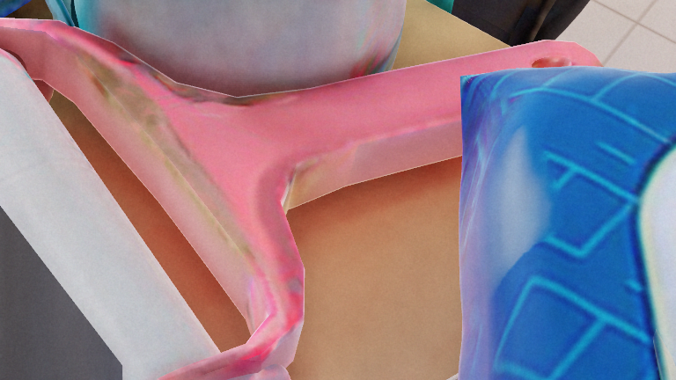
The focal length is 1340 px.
> Please report the distance between the lens and the spot at pixel column 239, row 26. I need it in cm.
29.4 centimeters.
> Am I right that the spot at pixel column 386, row 48 is closer to the camera than the spot at pixel column 642, row 162, or not?
No.
> Is the spot at pixel column 656, row 70 out past 300 centimeters from the camera?
No.
> Between the spot at pixel column 163, row 76 and the spot at pixel column 266, row 310, which is at greater depth?
The spot at pixel column 163, row 76.
> So how far away from us is the spot at pixel column 261, row 324 in this picture (cm)?
25.6 centimeters.
